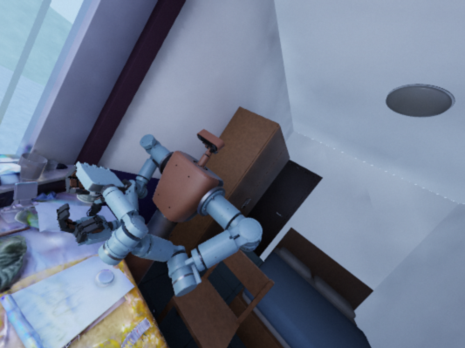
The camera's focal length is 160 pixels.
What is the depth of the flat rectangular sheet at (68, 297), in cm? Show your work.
Physical size ≈ 21.7 cm
Edges: (57, 273), (84, 333)
Size in the image = √((84 − 57)² + (333 − 273)²) = 66 px
Depth = focal length × physical size / size in the image = 160 × 21.7 / 66 = 52.6 cm
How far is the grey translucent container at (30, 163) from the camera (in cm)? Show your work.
Physical size ≈ 12.1 cm
Edges: (25, 179), (35, 154)
Size in the image = √((35 − 25)² + (179 − 154)²) = 27 px
Depth = focal length × physical size / size in the image = 160 × 12.1 / 27 = 71.7 cm
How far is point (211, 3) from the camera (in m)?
1.047
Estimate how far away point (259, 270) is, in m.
1.207
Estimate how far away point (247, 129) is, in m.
1.703
